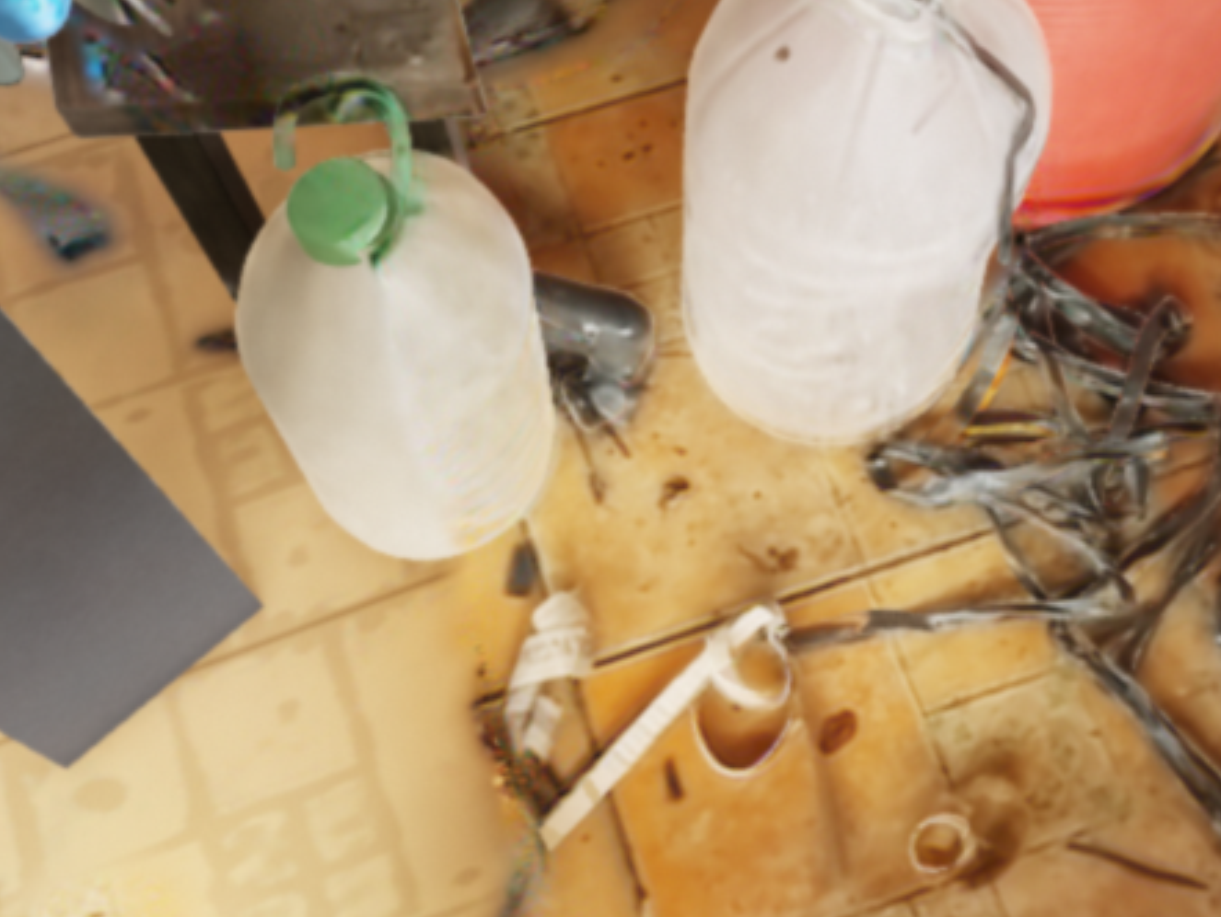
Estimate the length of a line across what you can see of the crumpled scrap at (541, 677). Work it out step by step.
True span ≈ 9.7 cm
Edge pixels: (515, 756), (569, 595)
Span in pixels = sqrt((569 - 515)^2 + (756 - 595)^2) = 170 px
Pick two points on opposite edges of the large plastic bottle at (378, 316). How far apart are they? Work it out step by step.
True span ≈ 14.2 cm
Edge pixels: (237, 341), (532, 290)
Span in pixels = sqrt((532 - 237)^2 + (341 - 290)^2) = 299 px
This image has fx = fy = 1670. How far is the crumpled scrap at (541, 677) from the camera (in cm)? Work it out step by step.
Depth = focal length * true span / span in pixels = 1670 * 9.7 / 170 = 95.3 cm
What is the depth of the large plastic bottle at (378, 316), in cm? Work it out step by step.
Depth = focal length * true span / span in pixels = 1670 * 14.2 / 299 = 79.3 cm
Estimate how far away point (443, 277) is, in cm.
76.9
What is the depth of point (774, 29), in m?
0.750
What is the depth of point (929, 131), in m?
0.748
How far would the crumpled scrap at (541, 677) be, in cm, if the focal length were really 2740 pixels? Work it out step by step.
Depth = focal length * true span / span in pixels = 2740 * 9.7 / 170 = 156.3 cm
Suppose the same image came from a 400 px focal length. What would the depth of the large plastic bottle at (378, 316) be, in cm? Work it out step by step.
Depth = focal length * true span / span in pixels = 400 * 14.2 / 299 = 19.0 cm
